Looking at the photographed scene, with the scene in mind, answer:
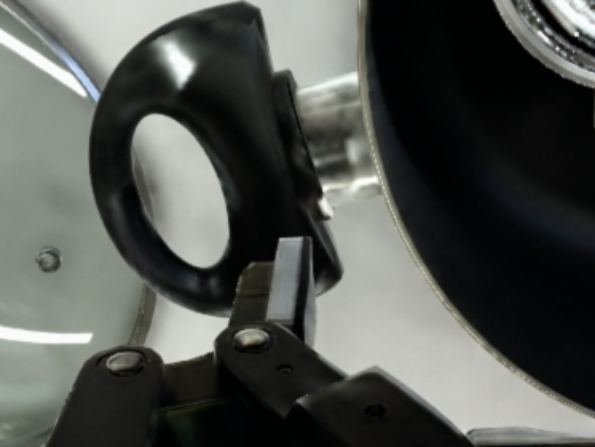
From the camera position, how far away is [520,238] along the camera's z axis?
0.292m

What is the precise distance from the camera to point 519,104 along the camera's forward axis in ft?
0.931

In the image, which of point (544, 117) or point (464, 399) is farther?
point (464, 399)

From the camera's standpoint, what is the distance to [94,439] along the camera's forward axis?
0.096 m

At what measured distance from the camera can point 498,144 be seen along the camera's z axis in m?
0.291

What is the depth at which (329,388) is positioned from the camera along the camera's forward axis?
0.097 meters

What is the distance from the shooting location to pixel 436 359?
340 mm

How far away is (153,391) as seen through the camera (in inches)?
4.17

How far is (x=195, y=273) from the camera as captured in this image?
20.5cm

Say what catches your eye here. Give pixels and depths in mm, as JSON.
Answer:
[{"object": "pot", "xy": [520, 29], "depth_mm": 207}]

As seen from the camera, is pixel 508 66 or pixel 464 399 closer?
pixel 508 66

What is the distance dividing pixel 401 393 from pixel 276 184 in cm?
10.6

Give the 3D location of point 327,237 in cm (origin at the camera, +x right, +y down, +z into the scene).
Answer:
(0.8, 0.4, 21.3)

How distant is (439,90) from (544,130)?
0.043 m

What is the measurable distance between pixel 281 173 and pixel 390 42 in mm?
95

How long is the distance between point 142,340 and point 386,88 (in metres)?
0.155

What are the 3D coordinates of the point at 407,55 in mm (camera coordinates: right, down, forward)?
(39, -60, 273)

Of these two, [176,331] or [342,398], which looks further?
[176,331]
